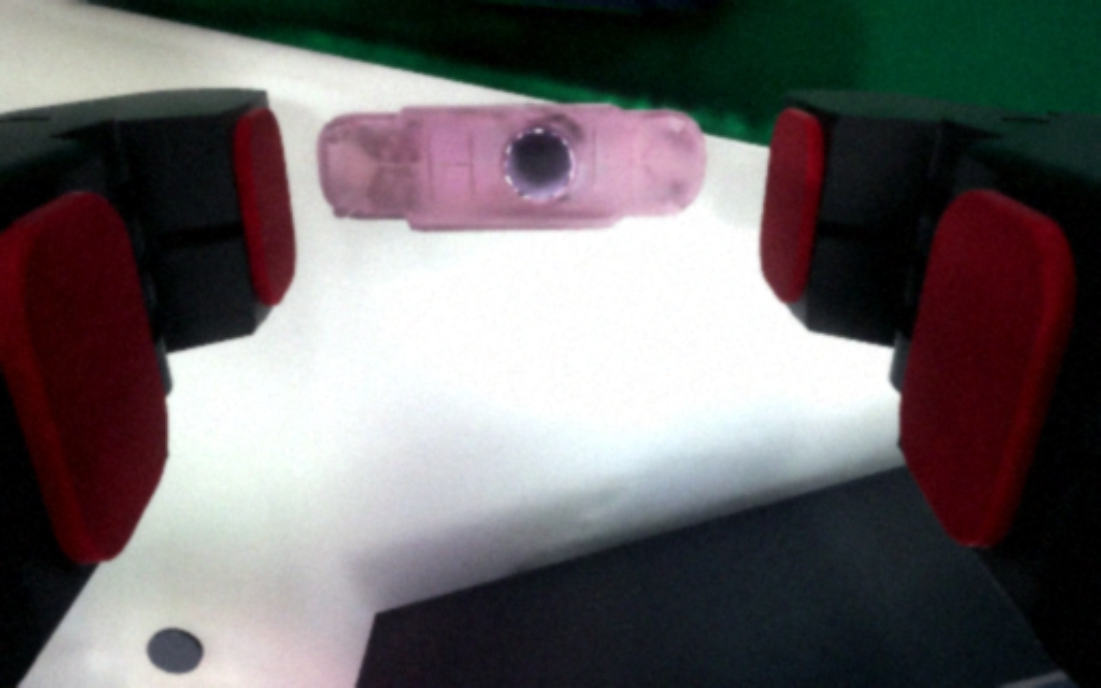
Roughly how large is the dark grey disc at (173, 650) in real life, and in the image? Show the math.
True size ≈ 1.6 cm
Edge pixels: (150, 639), (199, 663)
Size in pixels = √((199 - 150)² + (663 - 639)²) = 55 px
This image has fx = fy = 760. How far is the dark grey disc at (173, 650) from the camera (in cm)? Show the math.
Distance from the camera = focal length · true size / size in pixels = 760 · 1.6 / 55 = 22.1 cm
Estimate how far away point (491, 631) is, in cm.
19.7
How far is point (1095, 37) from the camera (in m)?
0.18
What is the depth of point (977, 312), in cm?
7.6
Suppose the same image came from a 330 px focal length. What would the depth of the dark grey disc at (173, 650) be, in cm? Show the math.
Distance from the camera = focal length · true size / size in pixels = 330 · 1.6 / 55 = 9.6 cm
